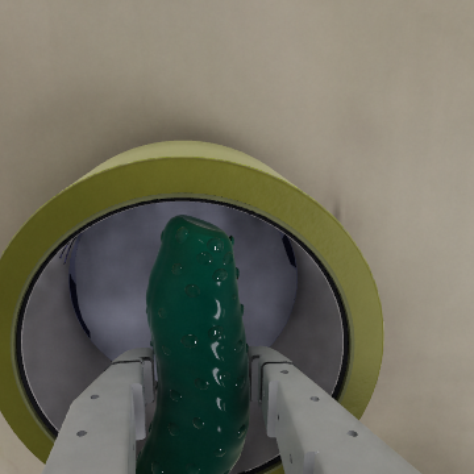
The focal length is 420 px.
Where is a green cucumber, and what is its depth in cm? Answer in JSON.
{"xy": [181, 294], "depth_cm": 8.3}
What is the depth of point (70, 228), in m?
0.093
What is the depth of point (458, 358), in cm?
15.6
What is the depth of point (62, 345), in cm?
13.1
